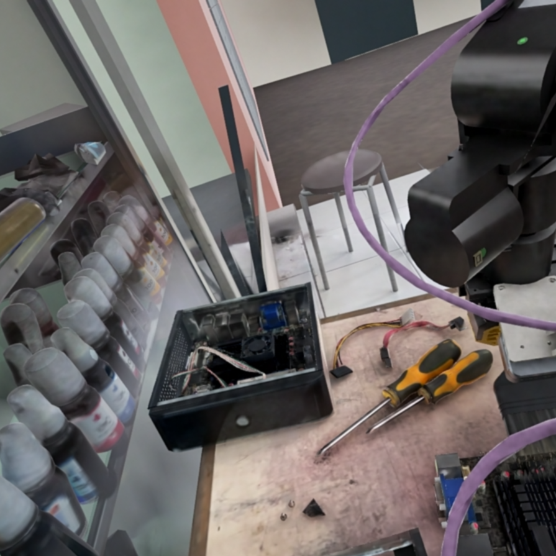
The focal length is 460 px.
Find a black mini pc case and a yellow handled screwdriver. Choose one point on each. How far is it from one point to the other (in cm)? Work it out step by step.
Black mini pc case: pixel (241, 346), depth ≈ 57.8 cm
Yellow handled screwdriver: pixel (471, 366), depth ≈ 50.7 cm
Difference in the image plane ≈ 27.2 cm
Depth difference = 57.8 - 50.7 = 7.1 cm
Straight-line distance = √(difference in the image plane² + depth difference²) = √(27.2² + 7.1²) = 28.1 cm
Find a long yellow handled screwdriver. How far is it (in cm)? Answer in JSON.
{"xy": [444, 352], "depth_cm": 52.4}
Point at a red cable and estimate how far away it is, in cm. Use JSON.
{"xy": [455, 322], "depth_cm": 57.9}
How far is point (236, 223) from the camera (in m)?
2.027
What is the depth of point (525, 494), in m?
0.373
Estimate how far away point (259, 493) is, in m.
0.444
